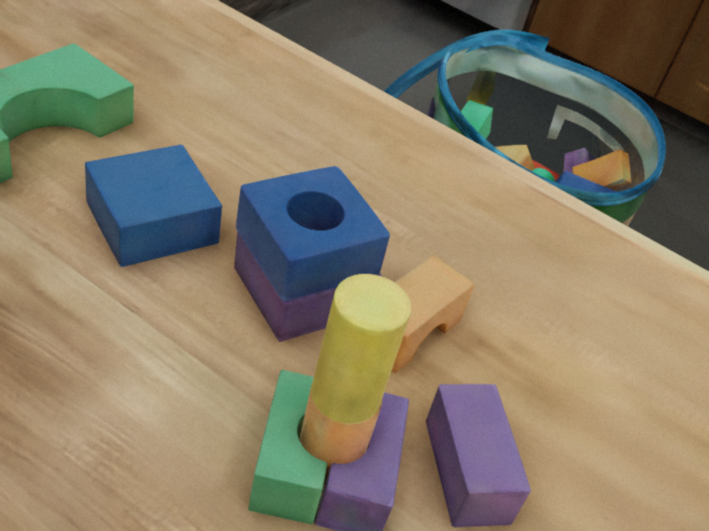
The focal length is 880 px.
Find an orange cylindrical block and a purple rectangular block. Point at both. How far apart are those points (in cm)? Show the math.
Orange cylindrical block: pixel (323, 436), depth ≈ 47.4 cm
Purple rectangular block: pixel (468, 428), depth ≈ 52.0 cm
Offset in the image plane ≈ 8.4 cm
Depth offset = 52.0 - 47.4 = 4.6 cm
Straight-line distance = √(offset in the image plane² + depth offset²) = √(8.4² + 4.6²) = 9.6 cm
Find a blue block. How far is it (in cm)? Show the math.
Pixel: (282, 232)
Opposite edges: (247, 247), (374, 212)
Size in pixels = √((374 - 247)² + (247 - 212)²) = 132 px
Real size ≈ 8.8 cm
Depth = focal length · real size / size in pixels = 880 · 8.8 / 132 = 58.7 cm
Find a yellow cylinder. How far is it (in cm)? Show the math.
Pixel: (360, 379)
Opposite edges: (323, 339), (395, 358)
Size in pixels = √((395 - 323)² + (358 - 339)²) = 74 px
Real size ≈ 3.7 cm
Depth = focal length · real size / size in pixels = 880 · 3.7 / 74 = 44.0 cm
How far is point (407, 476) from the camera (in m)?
0.534
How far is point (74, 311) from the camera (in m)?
0.579
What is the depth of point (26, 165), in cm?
67.1
